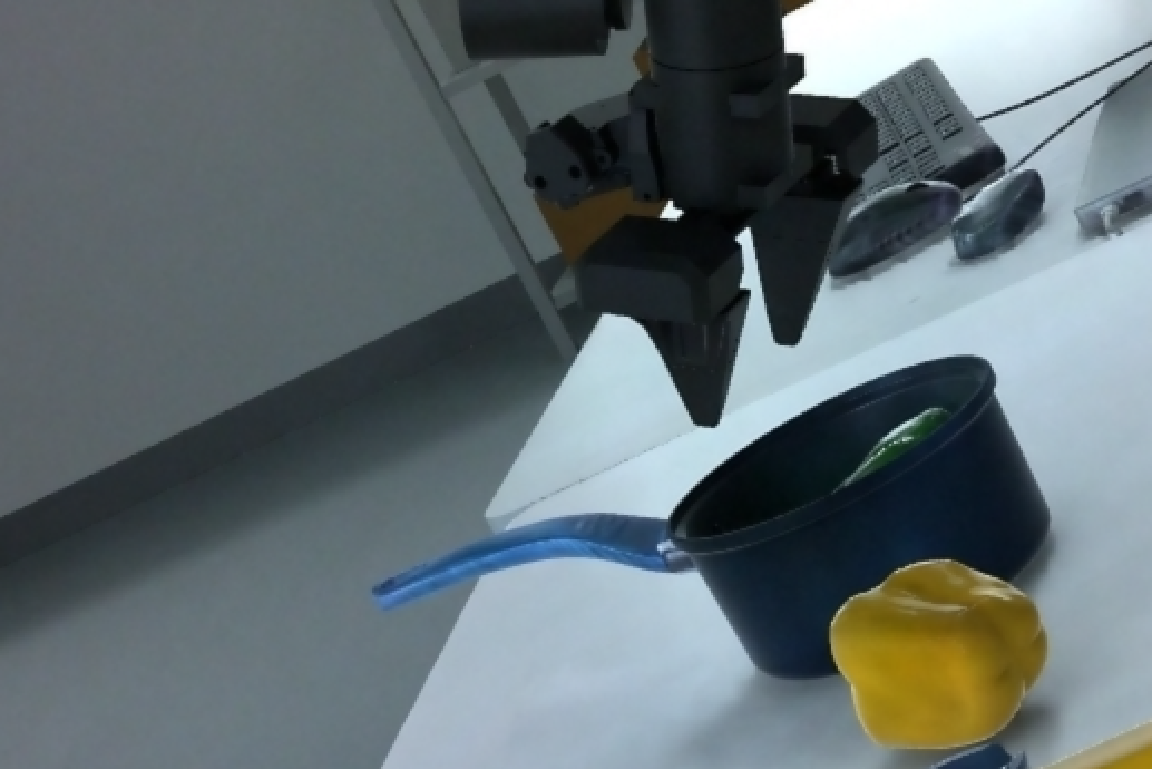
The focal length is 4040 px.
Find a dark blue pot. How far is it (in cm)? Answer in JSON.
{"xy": [787, 598], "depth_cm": 186.1}
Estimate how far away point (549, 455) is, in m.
2.597
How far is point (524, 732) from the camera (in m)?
2.047
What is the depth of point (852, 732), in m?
1.797
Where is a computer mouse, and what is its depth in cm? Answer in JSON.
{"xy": [883, 239], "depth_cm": 262.8}
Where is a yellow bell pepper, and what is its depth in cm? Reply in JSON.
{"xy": [936, 634], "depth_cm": 168.1}
